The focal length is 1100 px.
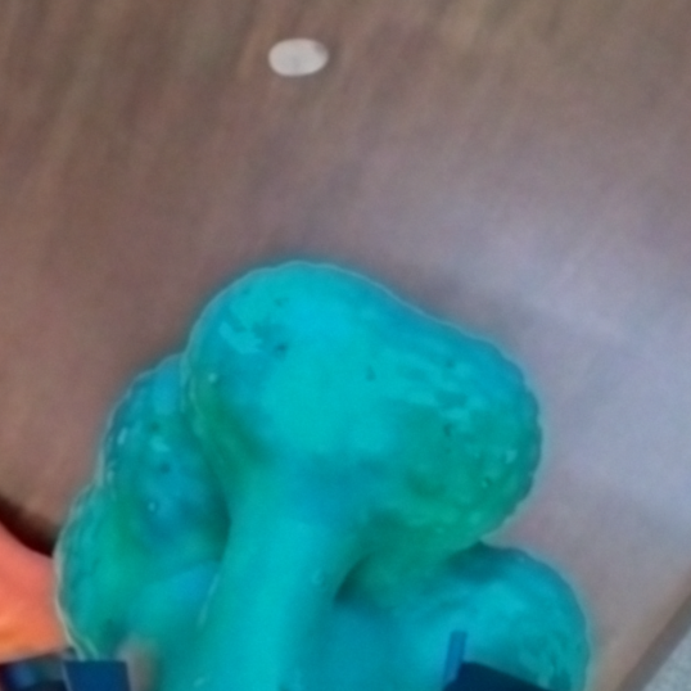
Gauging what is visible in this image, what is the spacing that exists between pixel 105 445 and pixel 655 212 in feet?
0.210

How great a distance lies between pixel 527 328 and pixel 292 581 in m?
0.057

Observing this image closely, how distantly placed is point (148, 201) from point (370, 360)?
0.048m

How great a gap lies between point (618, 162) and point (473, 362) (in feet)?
0.147

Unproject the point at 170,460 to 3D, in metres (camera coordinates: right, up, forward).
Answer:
(-0.014, -0.009, 0.088)

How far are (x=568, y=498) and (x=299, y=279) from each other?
6.3 cm

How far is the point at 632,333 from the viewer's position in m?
0.125

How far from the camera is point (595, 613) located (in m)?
0.141

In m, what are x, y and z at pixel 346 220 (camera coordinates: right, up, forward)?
(0.000, 0.014, 0.120)

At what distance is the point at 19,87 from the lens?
11.5 centimetres

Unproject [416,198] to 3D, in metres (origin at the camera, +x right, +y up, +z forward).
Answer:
(0.008, 0.016, 0.119)

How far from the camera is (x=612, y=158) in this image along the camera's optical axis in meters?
0.117

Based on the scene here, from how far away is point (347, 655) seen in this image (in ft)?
0.260

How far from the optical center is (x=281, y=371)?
8.0 cm

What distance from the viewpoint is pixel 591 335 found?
0.411 feet

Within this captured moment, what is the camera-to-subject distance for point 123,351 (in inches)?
5.02

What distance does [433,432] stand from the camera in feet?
0.262
